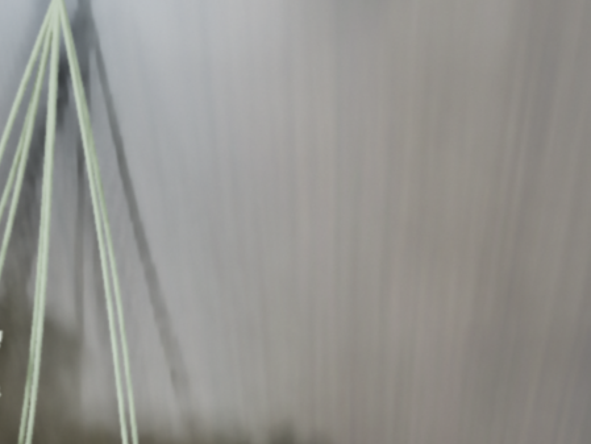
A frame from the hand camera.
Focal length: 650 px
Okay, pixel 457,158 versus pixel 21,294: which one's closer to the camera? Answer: pixel 457,158
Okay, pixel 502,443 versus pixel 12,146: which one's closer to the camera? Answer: pixel 12,146
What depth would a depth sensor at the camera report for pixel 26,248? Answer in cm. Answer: 24
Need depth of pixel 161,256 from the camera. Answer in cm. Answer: 23
